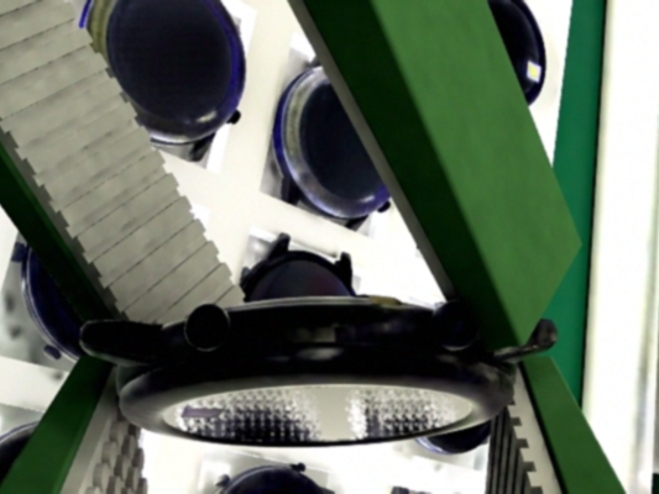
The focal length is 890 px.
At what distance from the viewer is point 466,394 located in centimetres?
10.2

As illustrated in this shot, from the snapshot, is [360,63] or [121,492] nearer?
[360,63]

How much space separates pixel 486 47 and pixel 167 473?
174mm

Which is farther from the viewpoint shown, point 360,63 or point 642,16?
point 642,16

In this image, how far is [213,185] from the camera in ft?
0.846

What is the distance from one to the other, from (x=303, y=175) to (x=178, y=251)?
0.139 meters

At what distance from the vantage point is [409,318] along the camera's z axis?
9.5 cm

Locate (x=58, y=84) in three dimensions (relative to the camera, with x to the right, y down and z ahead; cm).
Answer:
(-3.9, -2.3, 12.8)

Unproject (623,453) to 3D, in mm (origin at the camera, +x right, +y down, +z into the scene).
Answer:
(147, 103, 443)

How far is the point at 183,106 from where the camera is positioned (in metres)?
0.249

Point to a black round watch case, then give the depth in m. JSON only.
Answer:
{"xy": [265, 368], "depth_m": 0.092}

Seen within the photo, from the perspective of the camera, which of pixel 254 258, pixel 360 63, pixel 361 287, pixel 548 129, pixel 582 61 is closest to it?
pixel 360 63

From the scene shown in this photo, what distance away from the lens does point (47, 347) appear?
223 millimetres

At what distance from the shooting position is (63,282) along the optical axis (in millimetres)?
130

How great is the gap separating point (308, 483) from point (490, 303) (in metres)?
0.183

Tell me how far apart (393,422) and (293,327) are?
34mm

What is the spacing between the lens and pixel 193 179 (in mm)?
254

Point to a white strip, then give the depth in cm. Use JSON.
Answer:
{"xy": [628, 451], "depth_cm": 44.6}

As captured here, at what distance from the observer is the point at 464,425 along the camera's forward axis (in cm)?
12.1
